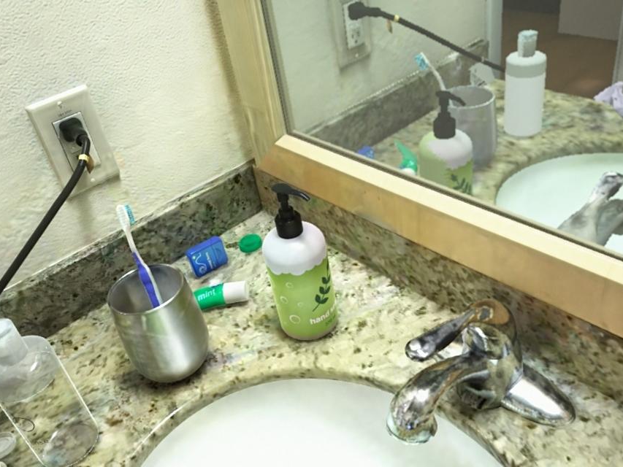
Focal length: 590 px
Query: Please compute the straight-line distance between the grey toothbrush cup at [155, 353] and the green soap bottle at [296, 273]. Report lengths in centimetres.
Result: About 16.1 centimetres.
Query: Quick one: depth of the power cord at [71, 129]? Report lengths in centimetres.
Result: About 64.8 centimetres.
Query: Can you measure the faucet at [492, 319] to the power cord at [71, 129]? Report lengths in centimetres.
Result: About 47.8 centimetres.
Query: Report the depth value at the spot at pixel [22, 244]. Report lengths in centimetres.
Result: About 68.9 centimetres.
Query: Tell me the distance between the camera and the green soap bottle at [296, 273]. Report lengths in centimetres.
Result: About 59.6 centimetres.
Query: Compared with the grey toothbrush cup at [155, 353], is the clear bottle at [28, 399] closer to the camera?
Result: Yes.
